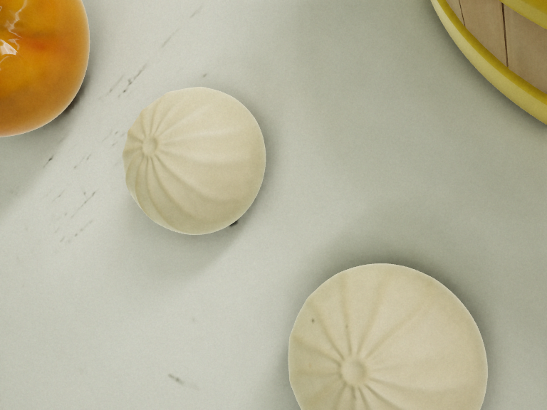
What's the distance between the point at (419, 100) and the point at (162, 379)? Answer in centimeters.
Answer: ~13.4 centimeters
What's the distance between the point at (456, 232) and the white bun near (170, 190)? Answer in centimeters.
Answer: ~8.7 centimeters
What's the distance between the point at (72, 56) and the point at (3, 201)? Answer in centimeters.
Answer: ~8.7 centimeters
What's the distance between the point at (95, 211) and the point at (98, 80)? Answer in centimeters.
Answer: ~6.1 centimeters
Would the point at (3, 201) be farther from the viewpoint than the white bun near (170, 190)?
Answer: Yep
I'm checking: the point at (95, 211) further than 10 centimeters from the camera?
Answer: Yep
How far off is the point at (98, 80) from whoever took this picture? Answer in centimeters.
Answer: ~23.3 centimeters
